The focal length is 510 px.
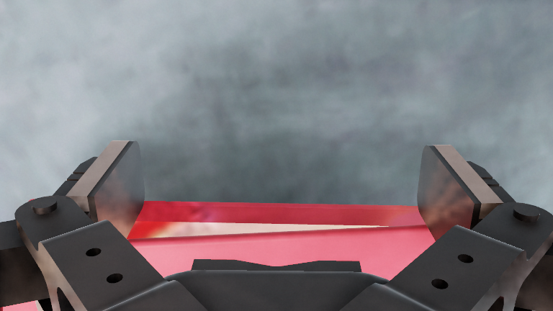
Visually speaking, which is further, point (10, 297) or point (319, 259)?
point (319, 259)

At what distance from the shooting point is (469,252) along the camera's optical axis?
86 mm

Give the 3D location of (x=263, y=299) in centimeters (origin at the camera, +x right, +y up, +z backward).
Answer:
(-0.2, -2.4, -8.4)

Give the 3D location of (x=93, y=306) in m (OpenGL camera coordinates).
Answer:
(-0.026, -0.022, -0.074)

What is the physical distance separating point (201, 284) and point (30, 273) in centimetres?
4.4

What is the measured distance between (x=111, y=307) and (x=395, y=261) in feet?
0.317

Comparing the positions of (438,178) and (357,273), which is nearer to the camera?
(357,273)

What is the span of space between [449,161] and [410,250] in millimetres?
31

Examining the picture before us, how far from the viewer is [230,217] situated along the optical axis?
159 mm

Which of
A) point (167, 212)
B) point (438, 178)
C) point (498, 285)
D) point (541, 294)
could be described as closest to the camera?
point (498, 285)

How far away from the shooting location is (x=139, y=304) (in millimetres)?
70

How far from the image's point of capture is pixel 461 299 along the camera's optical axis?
0.245ft

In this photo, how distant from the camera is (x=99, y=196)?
120 mm

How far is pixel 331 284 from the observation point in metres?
0.087

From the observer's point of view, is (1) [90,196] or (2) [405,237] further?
(2) [405,237]

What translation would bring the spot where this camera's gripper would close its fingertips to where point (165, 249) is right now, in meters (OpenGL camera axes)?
(-0.032, -0.023, 0.019)

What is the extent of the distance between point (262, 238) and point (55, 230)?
0.188 ft

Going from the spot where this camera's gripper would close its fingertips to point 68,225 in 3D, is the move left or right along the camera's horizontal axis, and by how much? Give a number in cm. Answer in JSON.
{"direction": "left", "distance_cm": 4.3}

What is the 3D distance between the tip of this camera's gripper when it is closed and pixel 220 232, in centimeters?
2.9

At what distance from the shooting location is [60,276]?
0.270ft

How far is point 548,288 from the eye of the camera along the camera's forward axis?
10.5cm

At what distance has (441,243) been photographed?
0.088m

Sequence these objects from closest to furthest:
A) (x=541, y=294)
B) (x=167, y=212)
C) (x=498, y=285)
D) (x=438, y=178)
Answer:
(x=498, y=285)
(x=541, y=294)
(x=438, y=178)
(x=167, y=212)

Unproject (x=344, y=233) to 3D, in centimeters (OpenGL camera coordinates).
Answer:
(1.9, -2.2, -14.4)
